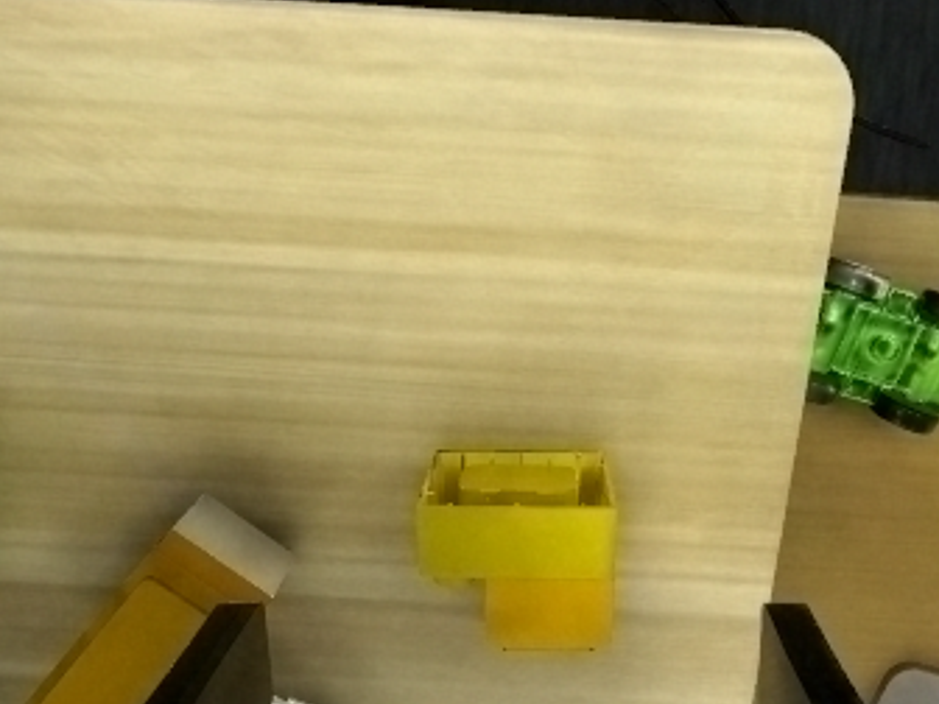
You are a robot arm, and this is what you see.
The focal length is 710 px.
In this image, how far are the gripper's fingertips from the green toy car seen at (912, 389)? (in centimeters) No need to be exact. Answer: The gap from the gripper tips to the green toy car seen at (912, 389) is around 25 cm.
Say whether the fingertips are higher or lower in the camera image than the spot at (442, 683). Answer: In the camera image, the fingertips appear higher than the spot at (442, 683).
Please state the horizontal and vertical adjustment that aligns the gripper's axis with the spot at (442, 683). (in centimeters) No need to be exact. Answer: The alignment correction needed for the spot at (442, 683) in the tool frame is 3 cm left and 8 cm down.
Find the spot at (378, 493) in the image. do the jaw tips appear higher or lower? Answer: In the image, the jaw tips appear lower than the spot at (378, 493).
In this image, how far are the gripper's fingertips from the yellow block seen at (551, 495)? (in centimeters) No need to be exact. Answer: The gap from the gripper tips to the yellow block seen at (551, 495) is around 4 cm.
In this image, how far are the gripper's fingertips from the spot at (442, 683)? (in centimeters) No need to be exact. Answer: The gap from the gripper tips to the spot at (442, 683) is around 11 cm.
